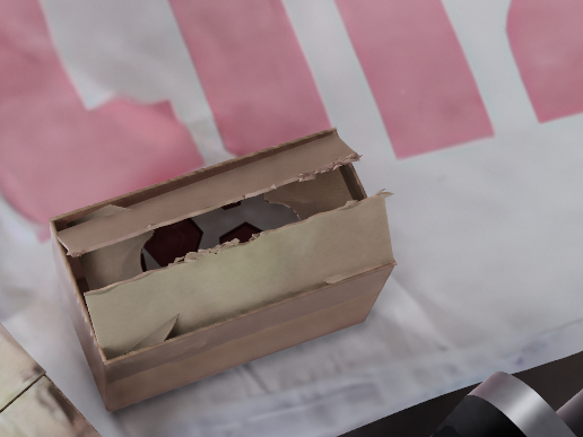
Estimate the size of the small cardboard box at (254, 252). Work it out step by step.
Physical size ≈ 22.8 cm
Edge pixels: (71, 318), (385, 206)
Size in the image = sqrt((385 - 71)^2 + (318 - 206)^2) = 333 px
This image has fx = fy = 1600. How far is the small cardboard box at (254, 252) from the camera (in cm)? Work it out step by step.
Distance from the camera = focal length * physical size / size in the image = 1600 * 22.8 / 333 = 109.5 cm
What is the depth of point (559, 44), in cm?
133.8
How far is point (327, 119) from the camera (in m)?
1.291
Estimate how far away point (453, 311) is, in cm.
124.9
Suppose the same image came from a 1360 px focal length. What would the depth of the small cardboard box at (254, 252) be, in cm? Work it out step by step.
Distance from the camera = focal length * physical size / size in the image = 1360 * 22.8 / 333 = 93.1 cm
